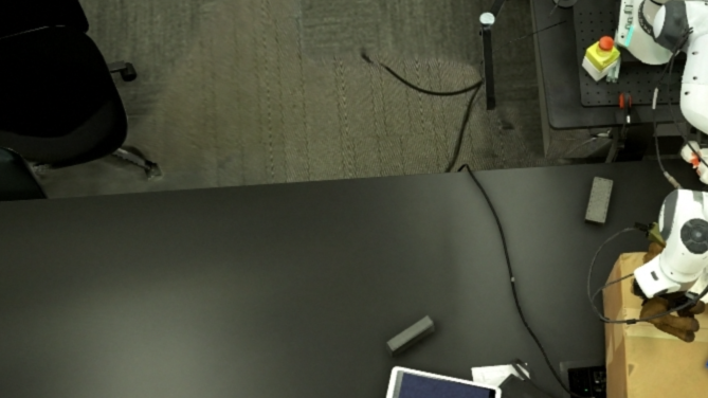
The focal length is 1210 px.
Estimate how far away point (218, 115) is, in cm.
413.5
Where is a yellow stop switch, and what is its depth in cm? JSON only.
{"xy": [604, 48], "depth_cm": 301.3}
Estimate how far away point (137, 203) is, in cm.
323.0
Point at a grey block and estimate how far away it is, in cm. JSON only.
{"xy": [599, 201], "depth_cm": 311.9}
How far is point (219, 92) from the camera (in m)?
4.171
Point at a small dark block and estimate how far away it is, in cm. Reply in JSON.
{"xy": [403, 342], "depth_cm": 297.4}
